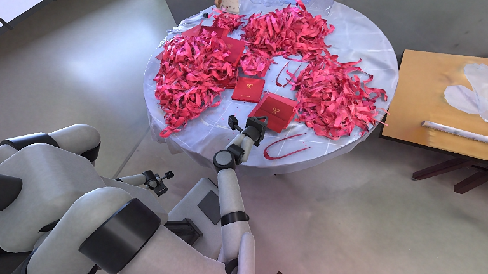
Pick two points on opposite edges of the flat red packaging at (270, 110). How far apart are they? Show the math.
Real size ≈ 13.7 cm
Edges: (261, 105), (287, 121)
Apparent size = sqrt((287 - 261)^2 + (121 - 105)^2) = 31 px
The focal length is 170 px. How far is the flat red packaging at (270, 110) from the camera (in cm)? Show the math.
Depth = focal length * real size / apparent size = 170 * 13.7 / 31 = 75.1 cm
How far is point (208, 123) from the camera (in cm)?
79.7
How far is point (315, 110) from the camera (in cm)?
73.9
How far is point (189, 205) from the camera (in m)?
1.24
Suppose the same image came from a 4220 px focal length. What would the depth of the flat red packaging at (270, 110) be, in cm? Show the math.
Depth = focal length * real size / apparent size = 4220 * 13.7 / 31 = 1865.0 cm
